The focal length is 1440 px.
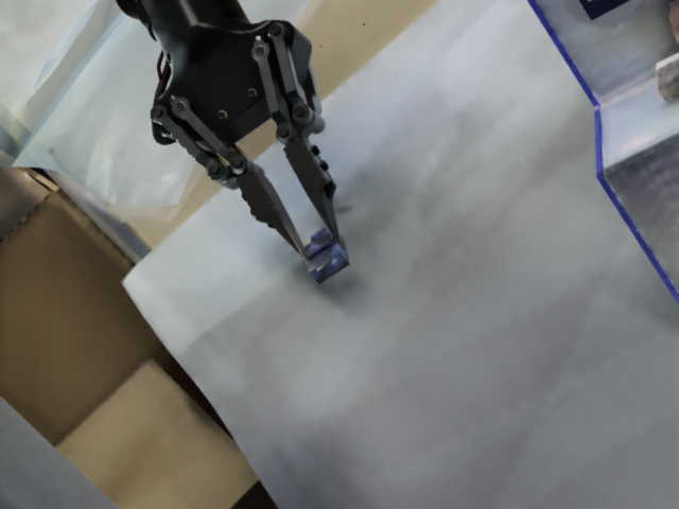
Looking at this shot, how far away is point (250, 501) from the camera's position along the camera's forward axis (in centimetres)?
99.3

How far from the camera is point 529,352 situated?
620mm

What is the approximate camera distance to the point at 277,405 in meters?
0.710

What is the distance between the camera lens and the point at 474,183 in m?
0.750

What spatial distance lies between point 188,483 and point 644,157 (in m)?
0.609

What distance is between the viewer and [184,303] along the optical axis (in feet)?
2.793

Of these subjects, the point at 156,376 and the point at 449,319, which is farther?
the point at 156,376

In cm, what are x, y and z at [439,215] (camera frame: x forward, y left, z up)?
(74.8, -5.2, 2.0)

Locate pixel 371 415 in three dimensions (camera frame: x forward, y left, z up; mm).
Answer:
(656, -15, -73)

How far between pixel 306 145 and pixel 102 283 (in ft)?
1.726

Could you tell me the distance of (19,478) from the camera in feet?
1.370

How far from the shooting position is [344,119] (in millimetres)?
904

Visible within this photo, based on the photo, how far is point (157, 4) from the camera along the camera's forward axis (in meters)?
0.772

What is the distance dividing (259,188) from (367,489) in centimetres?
19.0

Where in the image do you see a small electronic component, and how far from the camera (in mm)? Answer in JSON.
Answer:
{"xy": [324, 248], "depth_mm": 726}

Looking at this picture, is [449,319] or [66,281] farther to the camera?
[66,281]

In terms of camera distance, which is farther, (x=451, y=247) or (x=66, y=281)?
(x=66, y=281)

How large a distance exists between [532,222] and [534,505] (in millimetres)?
181
